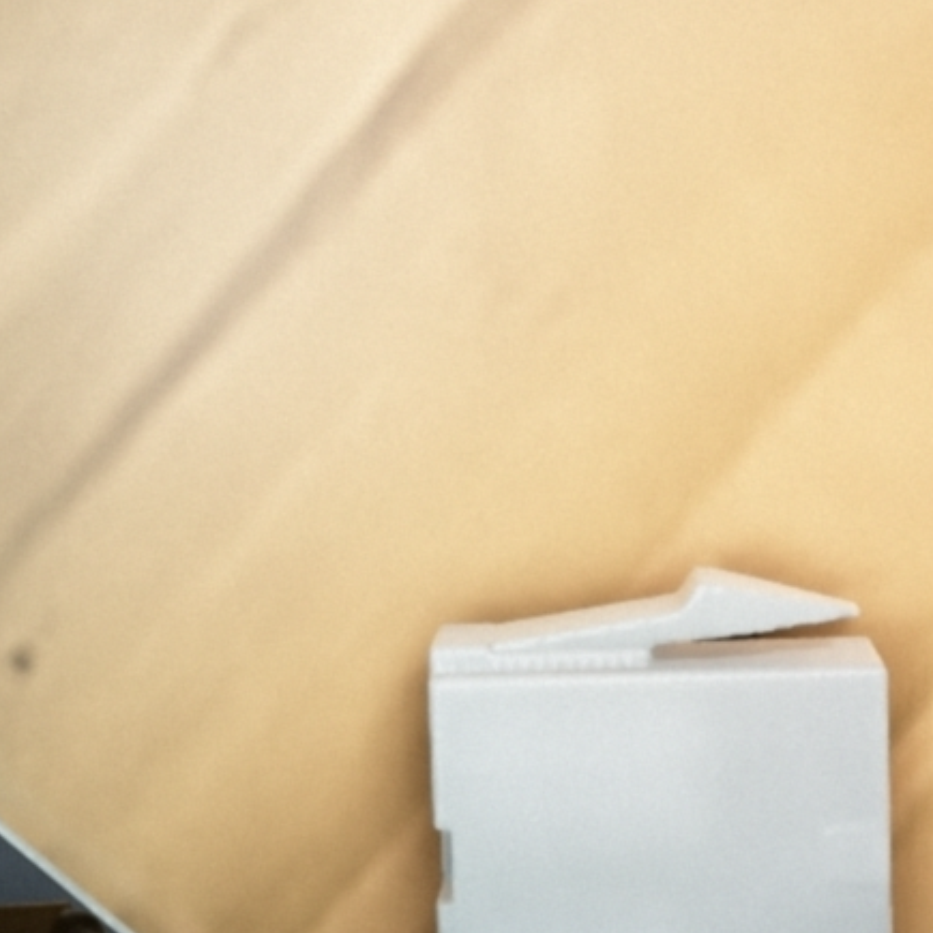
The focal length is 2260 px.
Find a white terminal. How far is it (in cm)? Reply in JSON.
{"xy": [670, 899], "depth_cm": 12.9}
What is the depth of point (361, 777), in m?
0.139
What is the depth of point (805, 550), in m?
0.137
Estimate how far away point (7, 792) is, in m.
0.139
